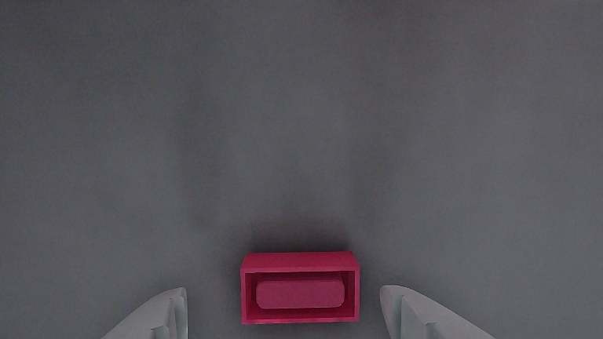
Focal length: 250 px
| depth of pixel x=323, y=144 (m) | 0.076 |
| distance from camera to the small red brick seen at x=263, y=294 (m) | 0.069 |
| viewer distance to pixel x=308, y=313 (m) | 0.071 |
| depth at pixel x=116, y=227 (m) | 0.077 |
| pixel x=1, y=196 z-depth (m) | 0.075 |
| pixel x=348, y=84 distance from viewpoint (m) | 0.075 |
